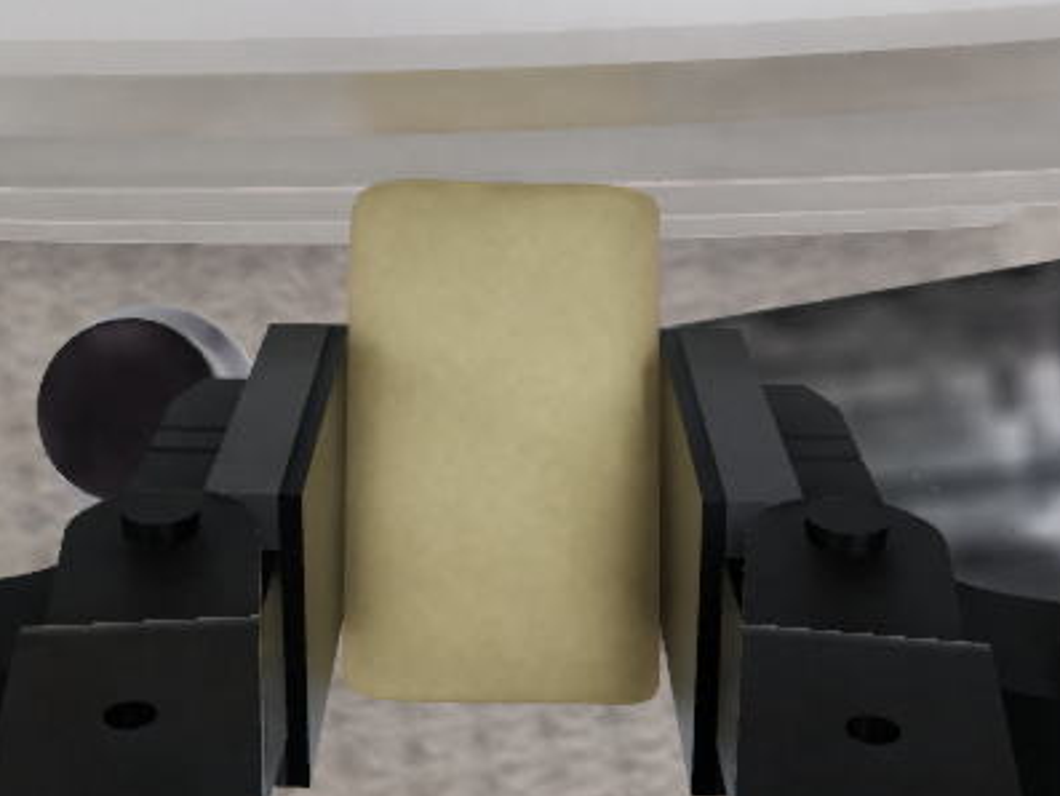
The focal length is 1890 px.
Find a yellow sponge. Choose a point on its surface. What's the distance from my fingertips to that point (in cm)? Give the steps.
Where the fingertips would meet: at (502, 464), depth ≈ 15.5 cm
Yellow sponge: at (463, 508), depth ≈ 15.0 cm
Ahead = object depth - fingertip depth = 15.0 - 15.5 = -0.5 cm
Right of the fingertips ≈ -0.3 cm
Down from the fingertips ≈ 0.3 cm
Total distance = √(ahead² + right² + down²) = √((-0.5)² + (-0.3)² + 0.3²) = 0.7 cm
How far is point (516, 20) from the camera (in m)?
0.120
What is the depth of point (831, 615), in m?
0.106
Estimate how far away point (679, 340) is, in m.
0.151
